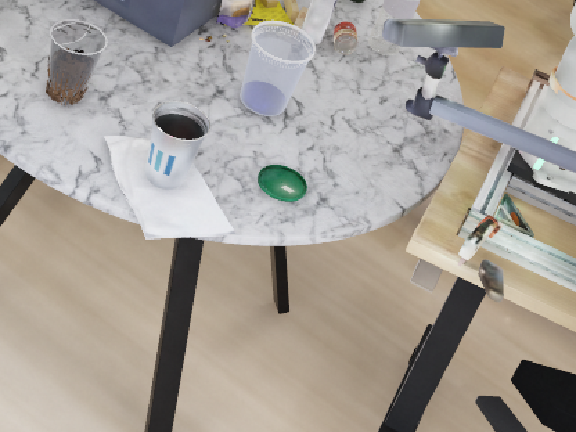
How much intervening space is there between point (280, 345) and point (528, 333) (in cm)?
64.7

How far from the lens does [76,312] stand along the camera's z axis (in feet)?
11.083

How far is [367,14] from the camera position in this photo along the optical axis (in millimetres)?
3166

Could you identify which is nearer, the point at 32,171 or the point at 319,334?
the point at 32,171

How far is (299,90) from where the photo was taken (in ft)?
9.539

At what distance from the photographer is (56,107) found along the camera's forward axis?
2.670 meters

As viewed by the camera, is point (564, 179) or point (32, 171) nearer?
point (32, 171)

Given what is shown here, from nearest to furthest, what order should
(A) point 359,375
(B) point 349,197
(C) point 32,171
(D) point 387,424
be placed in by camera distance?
1. (C) point 32,171
2. (B) point 349,197
3. (D) point 387,424
4. (A) point 359,375

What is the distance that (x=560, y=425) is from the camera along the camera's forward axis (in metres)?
2.557

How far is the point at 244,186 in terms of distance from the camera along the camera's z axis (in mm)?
2660

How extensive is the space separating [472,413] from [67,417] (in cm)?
91.6

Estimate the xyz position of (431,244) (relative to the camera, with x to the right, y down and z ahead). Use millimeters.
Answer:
(237, 47, 2607)

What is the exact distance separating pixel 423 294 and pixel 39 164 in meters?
1.419

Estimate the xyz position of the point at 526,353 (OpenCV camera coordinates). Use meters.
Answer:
(0.559, 0.322, 3.695)

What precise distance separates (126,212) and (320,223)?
33.3 centimetres

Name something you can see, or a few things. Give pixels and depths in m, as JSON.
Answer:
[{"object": "white paper", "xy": [179, 215], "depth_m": 2.554}, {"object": "cup", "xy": [172, 121], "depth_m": 2.586}, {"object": "snack pouch", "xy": [231, 3], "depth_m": 2.961}]

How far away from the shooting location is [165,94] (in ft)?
9.127

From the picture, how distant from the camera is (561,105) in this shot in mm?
2679
